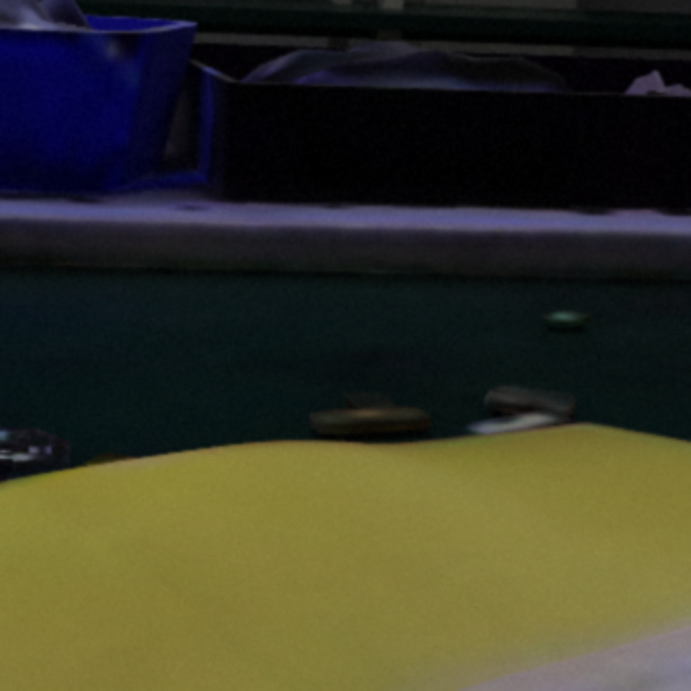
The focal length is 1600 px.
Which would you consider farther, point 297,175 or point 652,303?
point 297,175

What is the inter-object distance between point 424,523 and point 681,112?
0.807 ft

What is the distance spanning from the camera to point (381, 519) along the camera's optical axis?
0.581 ft

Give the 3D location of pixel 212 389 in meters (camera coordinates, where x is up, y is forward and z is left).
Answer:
(-0.007, 0.255, 0.021)

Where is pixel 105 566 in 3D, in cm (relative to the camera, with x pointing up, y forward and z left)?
(-2.2, 15.8, 2.4)

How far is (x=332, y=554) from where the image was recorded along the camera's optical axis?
0.544ft

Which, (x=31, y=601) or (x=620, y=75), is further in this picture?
(x=620, y=75)

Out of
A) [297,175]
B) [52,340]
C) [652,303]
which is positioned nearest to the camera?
[52,340]

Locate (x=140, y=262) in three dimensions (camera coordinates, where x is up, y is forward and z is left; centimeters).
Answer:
(1.8, 35.0, 4.5)

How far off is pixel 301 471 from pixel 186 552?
3.0 centimetres

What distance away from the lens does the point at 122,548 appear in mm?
162

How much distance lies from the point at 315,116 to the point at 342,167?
14mm

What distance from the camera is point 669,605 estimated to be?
0.171 m

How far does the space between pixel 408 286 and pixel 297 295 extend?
28 millimetres

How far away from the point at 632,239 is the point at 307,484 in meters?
0.198

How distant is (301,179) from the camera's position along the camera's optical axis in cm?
38.3

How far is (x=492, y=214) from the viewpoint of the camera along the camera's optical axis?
0.381 m

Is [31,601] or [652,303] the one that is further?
[652,303]

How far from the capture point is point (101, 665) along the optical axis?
0.144 meters

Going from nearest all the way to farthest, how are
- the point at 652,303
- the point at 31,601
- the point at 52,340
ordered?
1. the point at 31,601
2. the point at 52,340
3. the point at 652,303

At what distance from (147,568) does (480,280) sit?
211 mm

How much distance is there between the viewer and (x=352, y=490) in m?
0.185

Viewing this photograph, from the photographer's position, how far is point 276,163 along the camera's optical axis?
1.249ft
